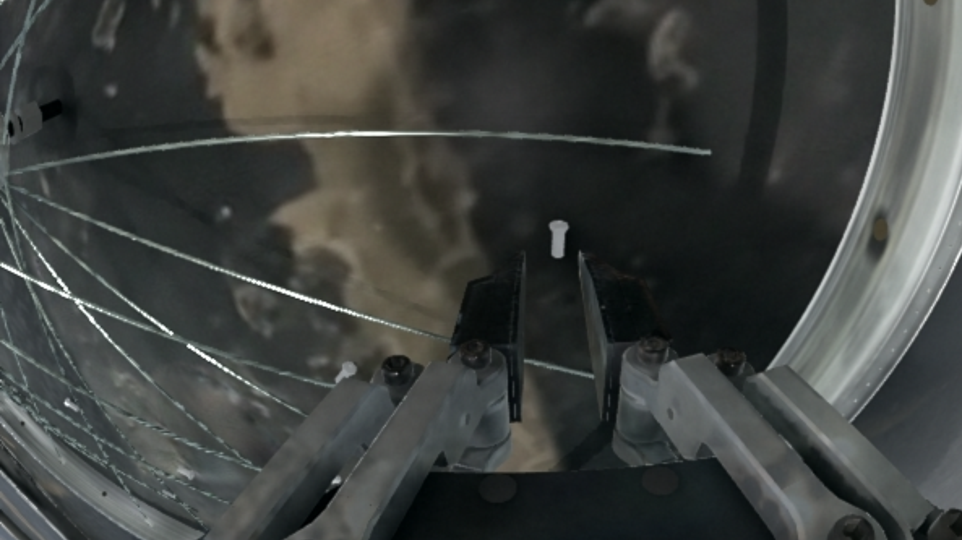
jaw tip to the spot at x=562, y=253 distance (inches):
0.4
